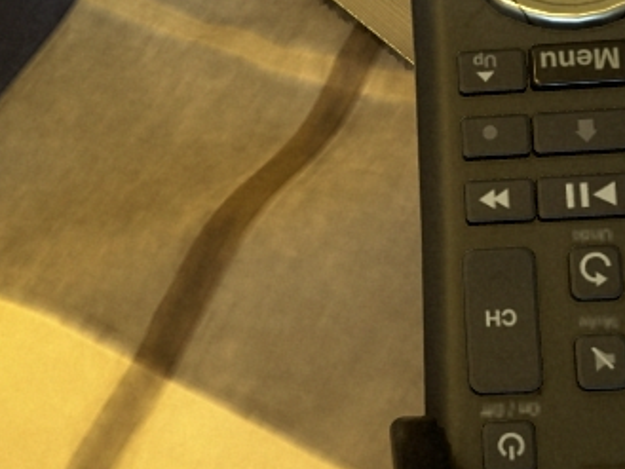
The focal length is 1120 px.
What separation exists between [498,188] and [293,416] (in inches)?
2.81

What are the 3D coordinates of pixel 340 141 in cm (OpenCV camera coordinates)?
(0.6, -1.9, 23.4)

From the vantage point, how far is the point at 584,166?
0.160 metres

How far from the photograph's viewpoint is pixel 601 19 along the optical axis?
16.4cm

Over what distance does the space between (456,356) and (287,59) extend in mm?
113

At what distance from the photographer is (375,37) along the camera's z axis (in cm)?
24.3

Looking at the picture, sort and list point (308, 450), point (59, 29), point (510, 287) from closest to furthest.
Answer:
1. point (510, 287)
2. point (308, 450)
3. point (59, 29)

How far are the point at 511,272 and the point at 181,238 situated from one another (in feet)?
0.289

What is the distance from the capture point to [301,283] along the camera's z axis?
0.216m

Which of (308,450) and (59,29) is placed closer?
(308,450)

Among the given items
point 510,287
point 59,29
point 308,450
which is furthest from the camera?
point 59,29

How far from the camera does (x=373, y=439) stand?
204mm

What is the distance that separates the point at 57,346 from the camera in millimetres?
224

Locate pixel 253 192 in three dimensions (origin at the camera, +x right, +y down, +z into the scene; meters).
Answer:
(-0.012, -0.008, 0.227)

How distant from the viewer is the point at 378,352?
0.210 m

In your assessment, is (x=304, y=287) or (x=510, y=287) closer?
(x=510, y=287)

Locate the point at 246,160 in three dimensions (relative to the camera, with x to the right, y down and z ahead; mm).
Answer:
(-14, -15, 237)

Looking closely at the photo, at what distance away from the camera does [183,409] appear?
214 millimetres

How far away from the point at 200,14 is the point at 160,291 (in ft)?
0.243

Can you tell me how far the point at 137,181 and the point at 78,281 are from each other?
2.6cm

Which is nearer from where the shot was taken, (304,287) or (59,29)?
(304,287)

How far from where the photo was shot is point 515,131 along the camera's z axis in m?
0.161

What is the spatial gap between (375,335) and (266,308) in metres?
0.022
